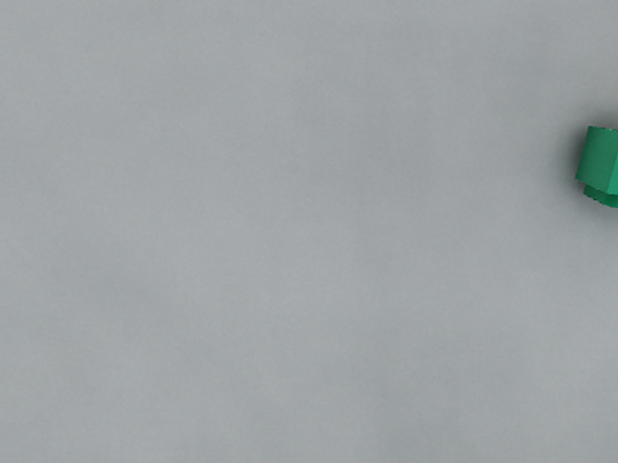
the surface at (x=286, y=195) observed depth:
23 cm
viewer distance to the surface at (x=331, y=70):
22 cm
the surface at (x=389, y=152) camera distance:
22 cm
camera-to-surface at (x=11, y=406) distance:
27 cm
